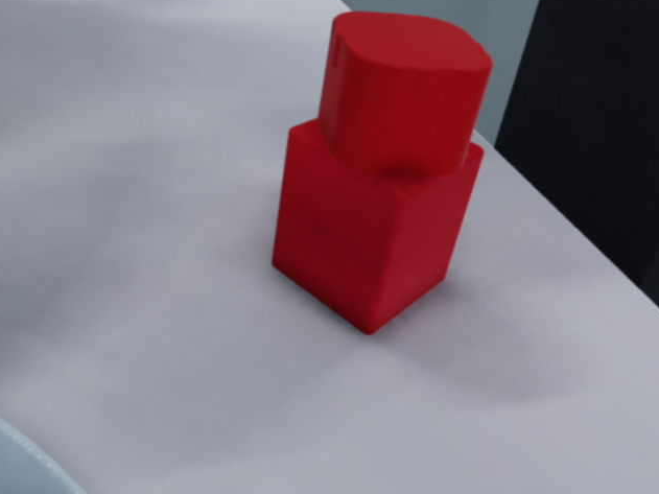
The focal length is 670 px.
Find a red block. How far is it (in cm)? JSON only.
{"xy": [381, 187], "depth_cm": 12.6}
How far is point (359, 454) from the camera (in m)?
0.119
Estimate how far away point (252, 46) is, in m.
0.270
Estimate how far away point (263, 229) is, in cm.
17.0
